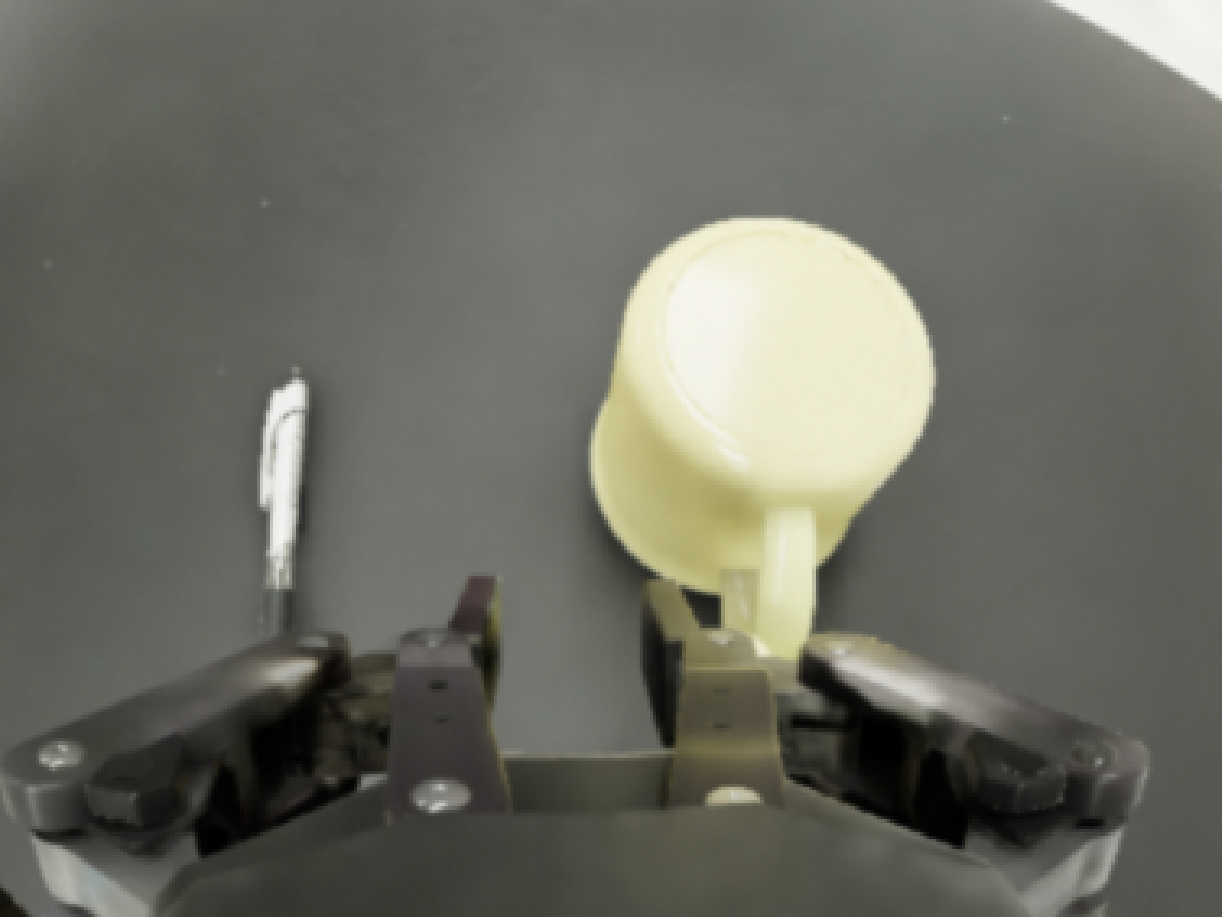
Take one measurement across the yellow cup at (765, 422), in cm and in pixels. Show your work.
Physical size ≈ 7.4 cm
Edge pixels: (621, 344), (880, 485)
Size in pixels = sqrt((880 - 621)^2 + (485 - 344)^2) = 295 px
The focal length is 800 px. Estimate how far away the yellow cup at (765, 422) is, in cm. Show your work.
Distance = focal length * physical size / size in pixels = 800 * 7.4 / 295 = 20.1 cm
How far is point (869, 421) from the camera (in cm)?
18.9
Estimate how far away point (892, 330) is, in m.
0.201
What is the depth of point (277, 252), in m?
0.321
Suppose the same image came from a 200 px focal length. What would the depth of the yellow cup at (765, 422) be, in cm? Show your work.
Distance = focal length * physical size / size in pixels = 200 * 7.4 / 295 = 5.0 cm
